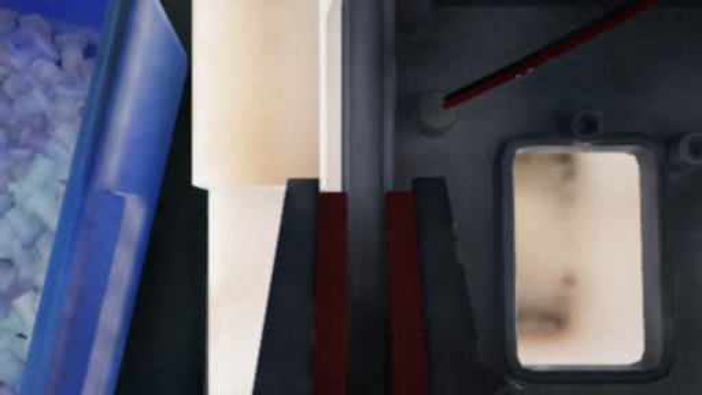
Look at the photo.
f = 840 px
(1) between pixel (x=682, y=333) and pixel (x=6, y=21) which is further from camera
Options: pixel (x=6, y=21) | pixel (x=682, y=333)
Solution: pixel (x=6, y=21)
(2) distance from camera to pixel (x=366, y=87)?
Options: 0.145 m | 0.224 m | 0.094 m
Solution: 0.094 m
(3) I need to know: is pixel (x=240, y=70) nearer the camera than pixel (x=590, y=200) is?
Options: No | Yes
Solution: Yes
